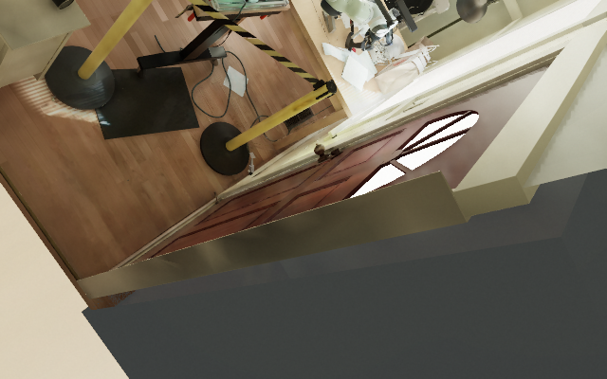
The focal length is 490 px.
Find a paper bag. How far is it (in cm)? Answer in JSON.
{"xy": [394, 75], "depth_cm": 302.0}
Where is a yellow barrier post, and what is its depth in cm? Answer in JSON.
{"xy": [226, 147], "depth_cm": 306.7}
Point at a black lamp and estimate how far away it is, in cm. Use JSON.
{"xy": [469, 13], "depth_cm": 303.6}
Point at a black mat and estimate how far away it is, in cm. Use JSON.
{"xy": [160, 99], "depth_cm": 291.8}
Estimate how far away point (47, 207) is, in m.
2.38
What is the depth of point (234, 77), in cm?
332.8
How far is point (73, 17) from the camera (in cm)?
202.5
